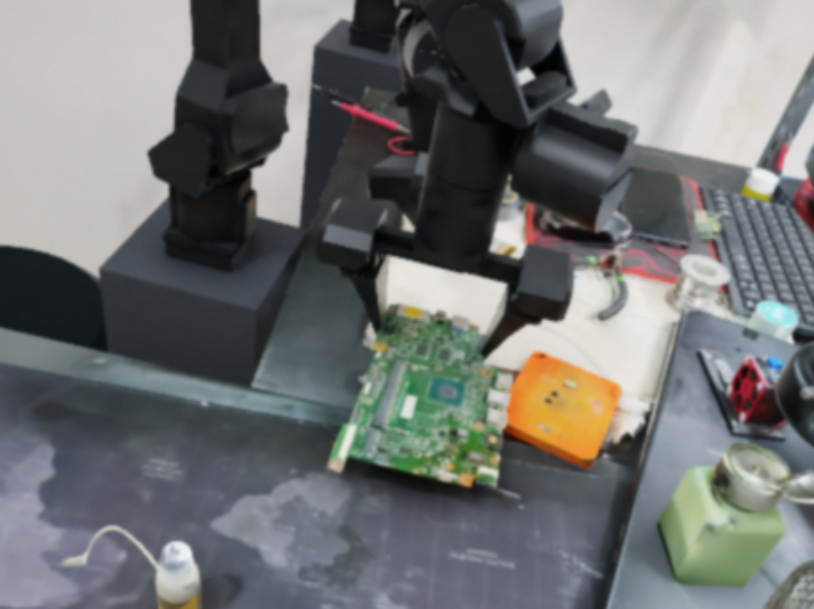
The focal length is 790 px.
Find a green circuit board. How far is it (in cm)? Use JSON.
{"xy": [405, 426], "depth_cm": 55.3}
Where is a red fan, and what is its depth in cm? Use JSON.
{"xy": [738, 378], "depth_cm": 64.7}
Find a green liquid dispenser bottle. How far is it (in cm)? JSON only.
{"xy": [709, 547], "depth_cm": 47.8}
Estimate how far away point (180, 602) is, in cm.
42.2
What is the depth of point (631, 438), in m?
0.619
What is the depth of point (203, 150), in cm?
60.5
